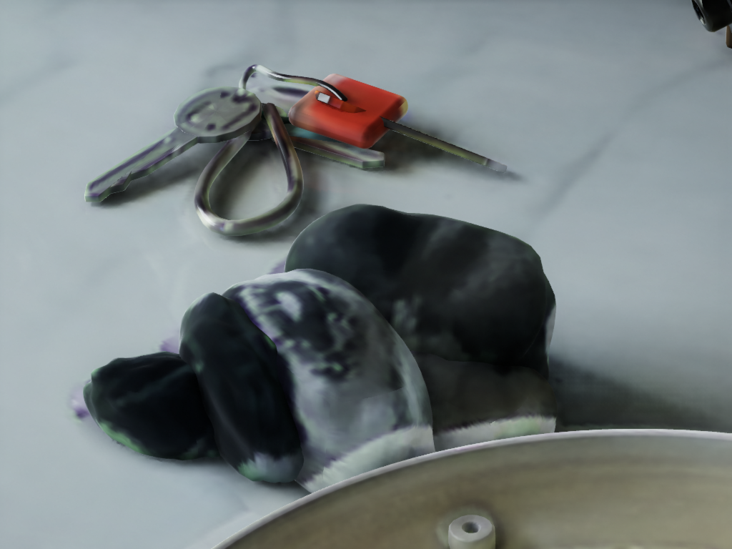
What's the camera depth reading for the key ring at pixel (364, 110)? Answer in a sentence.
Relative to the camera, the key ring at pixel (364, 110) sits at a depth of 659 millimeters.
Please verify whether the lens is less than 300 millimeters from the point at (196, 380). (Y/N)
N
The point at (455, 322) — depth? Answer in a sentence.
The point at (455, 322) has a depth from the camera of 553 millimeters.
